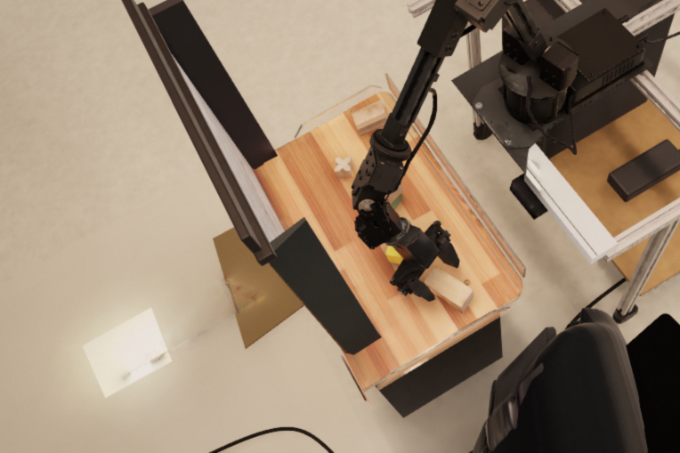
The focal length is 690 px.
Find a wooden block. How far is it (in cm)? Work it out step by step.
Position in the image: (435, 279)
Edge pixels: (429, 275), (469, 303)
Size in pixels = √((469 - 429)² + (303 - 275)²) = 49 px
Real size ≈ 6.5 cm
Depth = focal length × real size / size in pixels = 690 × 6.5 / 49 = 91.5 cm
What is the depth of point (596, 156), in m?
1.40
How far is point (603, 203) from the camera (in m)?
1.35
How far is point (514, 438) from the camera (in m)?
0.78
